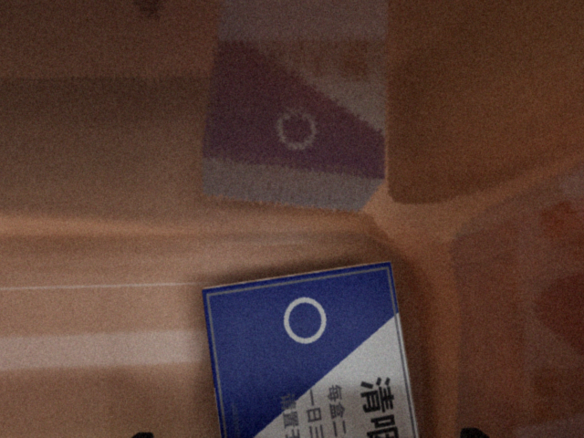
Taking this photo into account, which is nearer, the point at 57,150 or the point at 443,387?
the point at 57,150

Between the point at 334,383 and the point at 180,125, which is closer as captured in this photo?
the point at 180,125

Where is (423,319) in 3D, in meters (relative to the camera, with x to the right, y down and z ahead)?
(0.037, 0.028, 0.152)

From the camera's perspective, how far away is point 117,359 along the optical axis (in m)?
0.144

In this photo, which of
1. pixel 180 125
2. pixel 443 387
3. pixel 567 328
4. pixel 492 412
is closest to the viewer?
pixel 180 125

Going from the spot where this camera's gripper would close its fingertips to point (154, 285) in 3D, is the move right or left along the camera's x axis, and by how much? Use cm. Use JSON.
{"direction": "left", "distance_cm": 4.0}

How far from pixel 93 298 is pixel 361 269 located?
0.236 ft

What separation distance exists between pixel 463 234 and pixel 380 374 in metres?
0.039

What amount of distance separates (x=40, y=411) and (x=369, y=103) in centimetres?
12.3

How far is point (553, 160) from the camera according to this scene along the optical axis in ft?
0.264

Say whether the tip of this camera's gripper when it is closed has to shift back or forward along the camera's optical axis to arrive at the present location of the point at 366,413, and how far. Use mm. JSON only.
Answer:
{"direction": "forward", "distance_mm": 21}

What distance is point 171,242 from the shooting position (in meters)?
0.145

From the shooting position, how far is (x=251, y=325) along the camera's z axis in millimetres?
125

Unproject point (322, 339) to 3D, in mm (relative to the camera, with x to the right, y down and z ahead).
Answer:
(7, 28, 127)

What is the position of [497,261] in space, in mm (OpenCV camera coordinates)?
(43, 9, 114)

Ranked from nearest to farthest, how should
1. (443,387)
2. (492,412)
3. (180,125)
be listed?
1. (180,125)
2. (492,412)
3. (443,387)

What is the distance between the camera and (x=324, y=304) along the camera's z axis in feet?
0.419

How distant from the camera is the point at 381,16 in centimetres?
4.8

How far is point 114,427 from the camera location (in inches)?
5.61

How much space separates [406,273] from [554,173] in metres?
0.074

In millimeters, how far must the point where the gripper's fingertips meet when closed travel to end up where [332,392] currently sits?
22

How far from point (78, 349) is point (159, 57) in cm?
11.2

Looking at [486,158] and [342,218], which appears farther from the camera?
[342,218]

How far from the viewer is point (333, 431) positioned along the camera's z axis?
0.410 ft

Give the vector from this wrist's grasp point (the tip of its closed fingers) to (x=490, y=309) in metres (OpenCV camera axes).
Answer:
(0.042, -0.026, 0.016)

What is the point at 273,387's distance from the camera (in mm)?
124

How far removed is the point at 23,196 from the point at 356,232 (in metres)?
0.082
